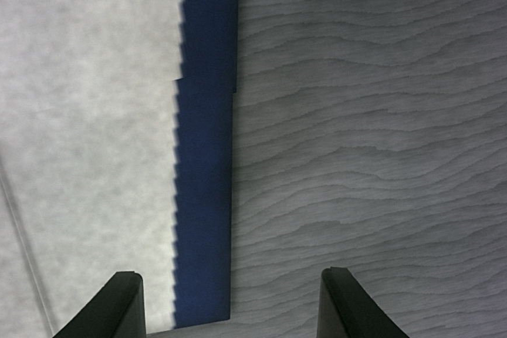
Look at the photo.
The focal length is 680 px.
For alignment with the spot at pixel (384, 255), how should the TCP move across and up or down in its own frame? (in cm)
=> Right by 4.7 centimeters, down by 1.8 centimeters
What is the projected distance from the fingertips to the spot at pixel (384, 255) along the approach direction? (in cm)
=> 5.7 centimeters
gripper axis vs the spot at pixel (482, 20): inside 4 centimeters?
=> No
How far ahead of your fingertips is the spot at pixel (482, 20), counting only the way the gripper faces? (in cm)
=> 6.3 centimeters
